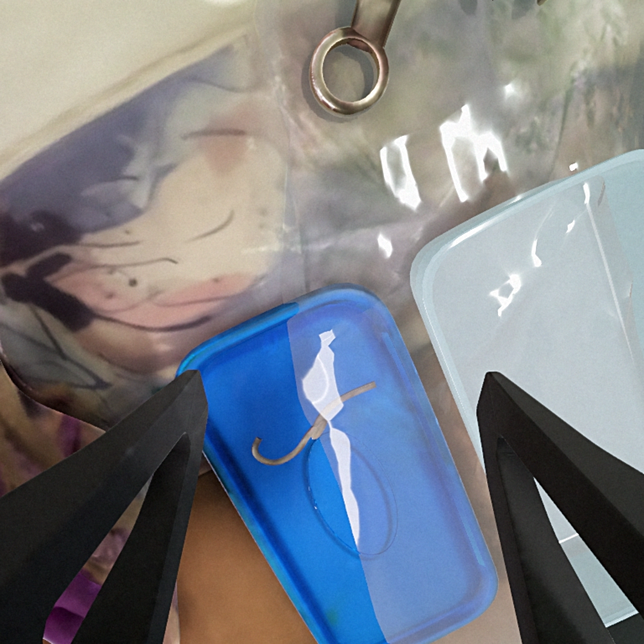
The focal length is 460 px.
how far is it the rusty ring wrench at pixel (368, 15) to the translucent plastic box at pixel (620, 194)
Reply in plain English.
My estimate is 12.2 centimetres.
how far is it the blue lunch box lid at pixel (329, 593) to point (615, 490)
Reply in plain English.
My estimate is 21.6 centimetres.
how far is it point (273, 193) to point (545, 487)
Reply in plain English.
My estimate is 14.9 centimetres.
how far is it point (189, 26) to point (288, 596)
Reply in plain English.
My estimate is 26.7 centimetres.
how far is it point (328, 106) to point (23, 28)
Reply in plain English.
My estimate is 11.2 centimetres.
